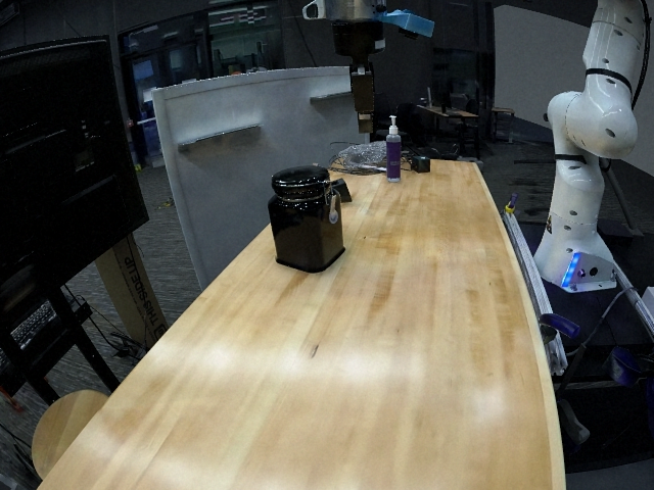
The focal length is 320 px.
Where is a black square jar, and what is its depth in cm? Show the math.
Position in the image: (304, 203)
Edges: (301, 166), (310, 273)
Apparent size = √((310 − 301)² + (273 − 166)²) = 107 px
Real size ≈ 20.1 cm
Distance = focal length × real size / apparent size = 320 × 20.1 / 107 = 60.1 cm
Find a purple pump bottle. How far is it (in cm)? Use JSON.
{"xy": [390, 147], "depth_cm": 96.2}
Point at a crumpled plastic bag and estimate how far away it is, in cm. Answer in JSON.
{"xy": [354, 153], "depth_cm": 113.6}
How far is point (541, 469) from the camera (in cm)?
22.9
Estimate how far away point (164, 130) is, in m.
0.989
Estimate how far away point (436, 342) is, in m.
0.423
